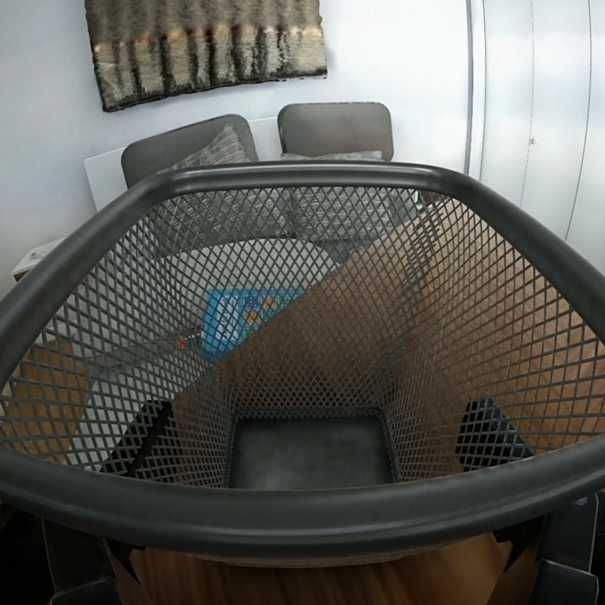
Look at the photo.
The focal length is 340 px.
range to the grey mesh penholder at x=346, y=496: 18 mm
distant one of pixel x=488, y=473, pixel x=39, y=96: pixel x=39, y=96
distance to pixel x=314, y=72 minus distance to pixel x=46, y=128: 337 mm
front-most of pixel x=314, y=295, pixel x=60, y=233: pixel x=314, y=295
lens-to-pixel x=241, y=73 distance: 1423 mm
